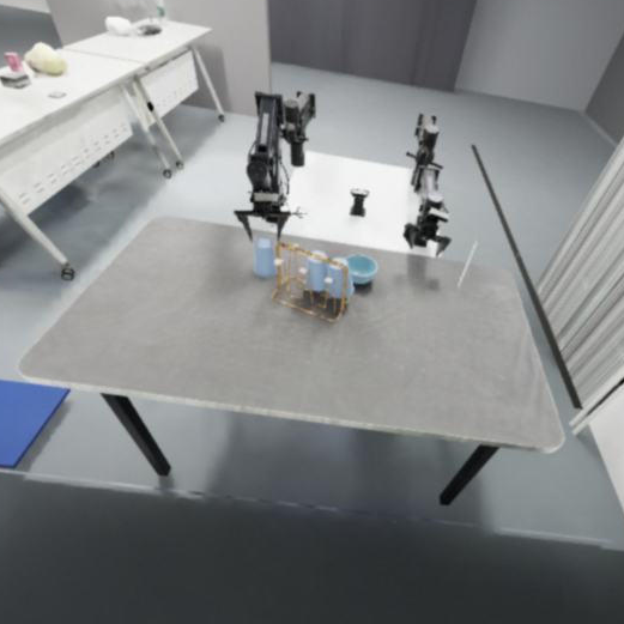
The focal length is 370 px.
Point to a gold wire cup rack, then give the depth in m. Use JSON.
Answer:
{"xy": [295, 247], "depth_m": 1.142}

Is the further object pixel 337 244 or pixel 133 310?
pixel 337 244

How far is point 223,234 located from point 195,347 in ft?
1.861

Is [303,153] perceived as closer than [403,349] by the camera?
No

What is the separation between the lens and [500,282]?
4.429 ft

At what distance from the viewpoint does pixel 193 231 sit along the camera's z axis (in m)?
1.492

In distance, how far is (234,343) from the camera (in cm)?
109.4

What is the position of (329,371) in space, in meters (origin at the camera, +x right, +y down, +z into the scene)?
(0.053, 0.167, 1.025)

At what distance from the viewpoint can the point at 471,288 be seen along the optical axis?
1317mm

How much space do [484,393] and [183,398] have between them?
801 mm

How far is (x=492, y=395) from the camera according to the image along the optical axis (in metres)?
0.972

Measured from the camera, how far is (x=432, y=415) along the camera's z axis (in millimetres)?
926

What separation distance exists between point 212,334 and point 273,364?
0.207 meters

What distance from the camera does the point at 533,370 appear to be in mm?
1041

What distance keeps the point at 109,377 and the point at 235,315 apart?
1.174 feet

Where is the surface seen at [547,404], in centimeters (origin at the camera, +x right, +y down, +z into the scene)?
(67.3, 26.1, 95.2)

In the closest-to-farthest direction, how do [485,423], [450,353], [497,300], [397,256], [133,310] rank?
[485,423] < [450,353] < [133,310] < [497,300] < [397,256]

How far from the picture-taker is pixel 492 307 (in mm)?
1245
